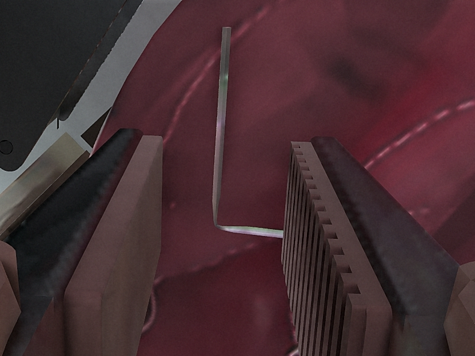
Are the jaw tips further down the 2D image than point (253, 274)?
No.
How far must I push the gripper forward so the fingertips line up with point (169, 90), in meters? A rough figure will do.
0.04 meters or so.
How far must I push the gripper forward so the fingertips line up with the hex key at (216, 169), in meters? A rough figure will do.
0.04 meters or so.
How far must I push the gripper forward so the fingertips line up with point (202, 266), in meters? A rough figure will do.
0.04 meters or so.
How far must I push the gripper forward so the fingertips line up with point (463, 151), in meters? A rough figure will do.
0.04 meters or so.
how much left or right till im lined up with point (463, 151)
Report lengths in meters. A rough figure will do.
0.05 meters right, roughly.
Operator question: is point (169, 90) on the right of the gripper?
no
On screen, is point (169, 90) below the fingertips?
No.
